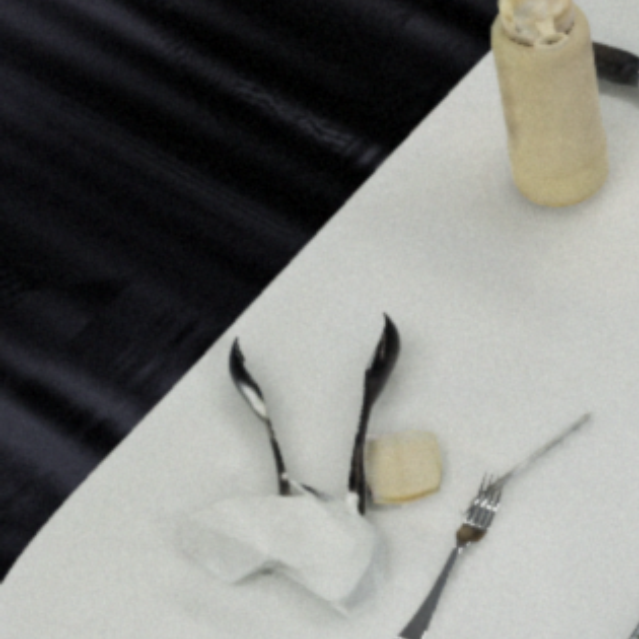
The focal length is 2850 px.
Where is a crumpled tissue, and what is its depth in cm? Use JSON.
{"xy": [307, 534], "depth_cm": 240.0}
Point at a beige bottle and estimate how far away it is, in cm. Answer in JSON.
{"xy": [558, 138], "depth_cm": 257.6}
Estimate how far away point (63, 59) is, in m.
3.884
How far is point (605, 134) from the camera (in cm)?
264.0
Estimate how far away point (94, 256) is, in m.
3.662
